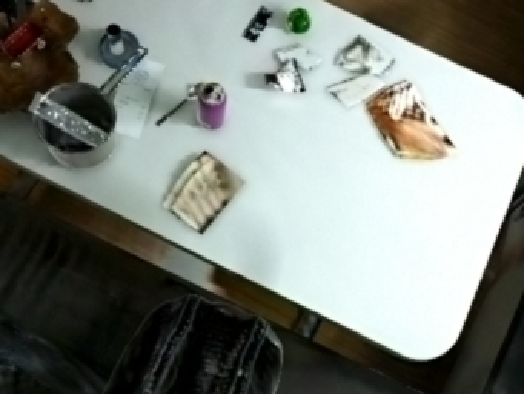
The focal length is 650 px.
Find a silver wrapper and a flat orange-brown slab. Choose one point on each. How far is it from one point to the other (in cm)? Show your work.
Silver wrapper: at (77, 123), depth ≈ 143.5 cm
Flat orange-brown slab: at (415, 120), depth ≈ 161.9 cm
Offset in the image plane ≈ 78.2 cm
Depth offset = 161.9 - 143.5 = 18.4 cm
Total distance = sqrt(offset in the image plane^2 + depth offset^2) = sqrt(78.2^2 + 18.4^2) = 80.3 cm
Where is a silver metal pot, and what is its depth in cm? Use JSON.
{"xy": [88, 97], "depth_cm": 146.8}
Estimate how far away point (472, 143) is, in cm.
164.3
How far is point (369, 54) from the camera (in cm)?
166.4
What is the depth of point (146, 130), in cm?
152.8
